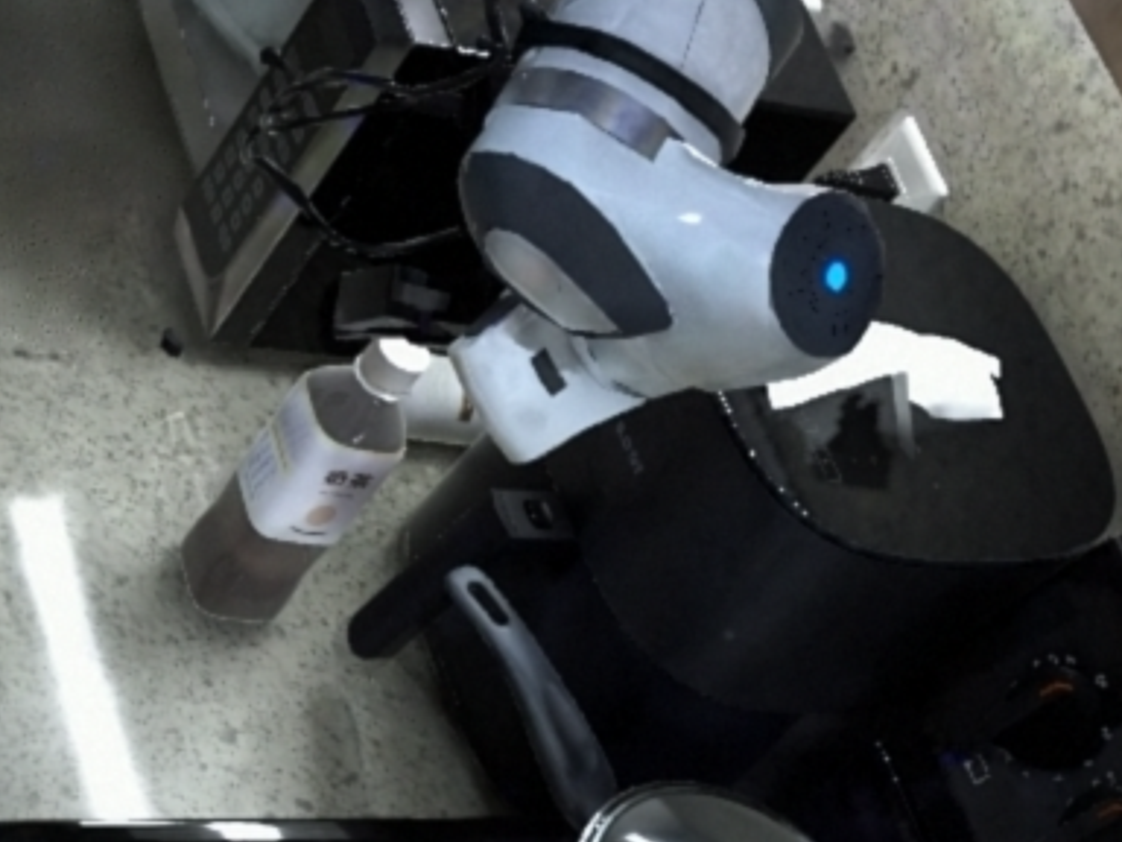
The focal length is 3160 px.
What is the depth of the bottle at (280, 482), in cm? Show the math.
Actual size: about 6.8 cm
Edges: (245, 456), (344, 530)
Apparent size = sqrt((344 - 245)^2 + (530 - 456)^2) = 124 px
Depth = focal length * actual size / apparent size = 3160 * 6.8 / 124 = 173.3 cm
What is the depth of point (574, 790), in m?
1.65
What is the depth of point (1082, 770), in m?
1.62
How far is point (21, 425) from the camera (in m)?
1.82
